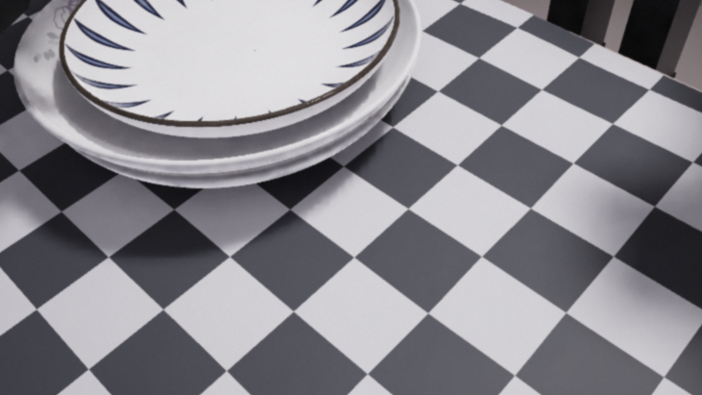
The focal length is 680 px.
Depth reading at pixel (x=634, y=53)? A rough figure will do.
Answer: approx. 76cm
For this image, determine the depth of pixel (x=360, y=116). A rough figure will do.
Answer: approx. 31cm
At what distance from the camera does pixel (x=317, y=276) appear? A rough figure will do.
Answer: approx. 32cm
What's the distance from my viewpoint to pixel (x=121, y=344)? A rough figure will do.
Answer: approx. 30cm
